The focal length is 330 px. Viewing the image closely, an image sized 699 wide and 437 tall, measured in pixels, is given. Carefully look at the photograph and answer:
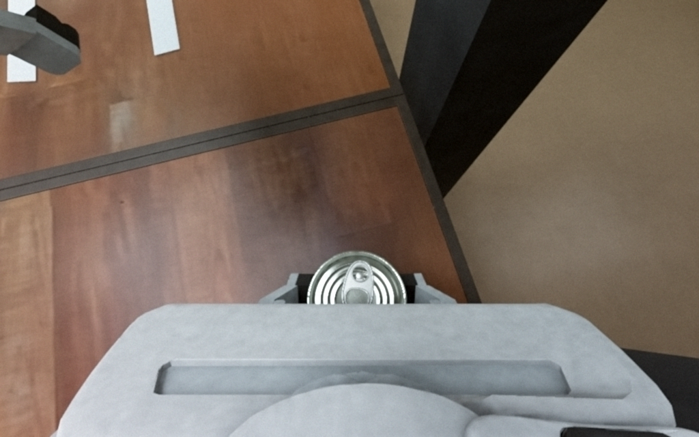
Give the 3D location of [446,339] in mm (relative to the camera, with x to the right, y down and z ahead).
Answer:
(39, 48, 132)

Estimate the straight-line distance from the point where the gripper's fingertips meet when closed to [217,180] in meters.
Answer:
0.170

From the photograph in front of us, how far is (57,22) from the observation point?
5.37 inches

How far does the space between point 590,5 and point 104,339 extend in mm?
542

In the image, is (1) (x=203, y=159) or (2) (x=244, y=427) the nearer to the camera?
(2) (x=244, y=427)

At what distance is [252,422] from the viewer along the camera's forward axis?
0.260 feet

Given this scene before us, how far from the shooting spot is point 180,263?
27.8cm

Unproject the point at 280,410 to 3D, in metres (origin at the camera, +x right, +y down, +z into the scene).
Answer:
(-0.016, 0.045, 0.077)

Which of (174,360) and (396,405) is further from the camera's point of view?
(174,360)

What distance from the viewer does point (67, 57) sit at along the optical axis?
0.140 metres

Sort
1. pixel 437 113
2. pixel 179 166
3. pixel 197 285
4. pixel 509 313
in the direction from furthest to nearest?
pixel 437 113
pixel 179 166
pixel 197 285
pixel 509 313

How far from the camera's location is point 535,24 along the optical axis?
13.28 inches

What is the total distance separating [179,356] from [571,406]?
0.424ft

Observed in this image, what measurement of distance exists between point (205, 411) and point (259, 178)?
0.734ft

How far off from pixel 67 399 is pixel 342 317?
25.4 cm

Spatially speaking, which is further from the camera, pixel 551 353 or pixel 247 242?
pixel 247 242

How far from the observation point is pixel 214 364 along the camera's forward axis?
12.2 cm

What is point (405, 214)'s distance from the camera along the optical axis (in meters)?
0.290

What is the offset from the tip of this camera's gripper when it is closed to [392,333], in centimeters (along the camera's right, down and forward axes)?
(1.3, 0.7, -7.4)

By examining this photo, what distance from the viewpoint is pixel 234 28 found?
0.346 metres

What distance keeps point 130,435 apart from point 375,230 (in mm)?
217

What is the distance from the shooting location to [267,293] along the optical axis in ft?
0.891

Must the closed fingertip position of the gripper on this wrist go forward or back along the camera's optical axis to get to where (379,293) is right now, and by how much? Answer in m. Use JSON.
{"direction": "back", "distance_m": 0.030}

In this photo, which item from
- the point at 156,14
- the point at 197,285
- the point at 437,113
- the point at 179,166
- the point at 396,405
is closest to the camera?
the point at 396,405

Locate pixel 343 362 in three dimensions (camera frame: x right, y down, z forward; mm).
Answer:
(-2, 53, 122)

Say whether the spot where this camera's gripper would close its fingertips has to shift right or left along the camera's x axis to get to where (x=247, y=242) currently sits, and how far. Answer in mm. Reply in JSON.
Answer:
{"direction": "left", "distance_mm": 92}

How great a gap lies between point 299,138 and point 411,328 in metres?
0.223
